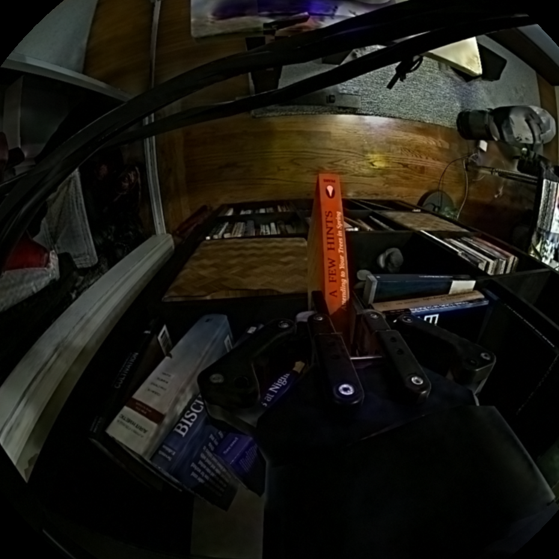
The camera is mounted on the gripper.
In this image, the depth of the blue book located at [183, 443] is roughly 8.1 inches.
The point at [250, 402] and the tan book located at [436, 301] differ in depth, and the closer of them is the point at [250, 402].
The z-distance from the camera to the point at [495, 250] is 23.7 inches.
